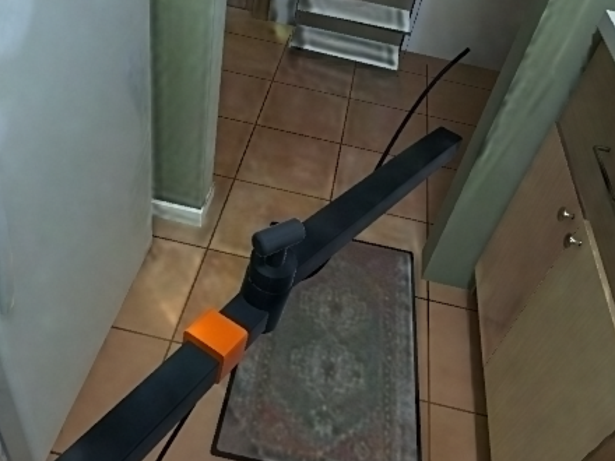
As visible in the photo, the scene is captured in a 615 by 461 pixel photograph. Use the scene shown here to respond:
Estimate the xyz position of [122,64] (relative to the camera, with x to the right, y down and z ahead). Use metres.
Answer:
(-0.362, -0.323, 1.139)

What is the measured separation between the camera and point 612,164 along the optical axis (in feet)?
3.66

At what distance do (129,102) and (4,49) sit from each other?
1.667 ft

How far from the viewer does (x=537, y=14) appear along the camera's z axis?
130.5 centimetres

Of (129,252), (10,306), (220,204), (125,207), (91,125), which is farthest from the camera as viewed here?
(220,204)

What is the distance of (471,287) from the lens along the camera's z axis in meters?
1.86

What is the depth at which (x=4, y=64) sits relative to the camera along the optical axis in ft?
2.40

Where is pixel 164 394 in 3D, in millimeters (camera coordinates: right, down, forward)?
(-71, 81, 295)

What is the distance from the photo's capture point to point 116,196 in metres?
1.29

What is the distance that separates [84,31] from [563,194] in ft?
3.27

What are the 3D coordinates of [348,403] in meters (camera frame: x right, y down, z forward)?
(0.102, 0.432, 1.513)

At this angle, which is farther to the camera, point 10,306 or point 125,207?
point 125,207

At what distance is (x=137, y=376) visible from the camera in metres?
1.47

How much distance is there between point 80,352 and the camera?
4.260 feet

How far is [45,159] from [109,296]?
0.58 meters

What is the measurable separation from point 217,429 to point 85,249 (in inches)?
21.14

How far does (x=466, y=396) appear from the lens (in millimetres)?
1597

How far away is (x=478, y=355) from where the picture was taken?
1699 mm

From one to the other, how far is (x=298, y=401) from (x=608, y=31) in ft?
3.52

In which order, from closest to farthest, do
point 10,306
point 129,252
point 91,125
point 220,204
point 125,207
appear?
point 10,306
point 91,125
point 125,207
point 129,252
point 220,204

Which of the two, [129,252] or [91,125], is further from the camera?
[129,252]

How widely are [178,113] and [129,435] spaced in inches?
55.55
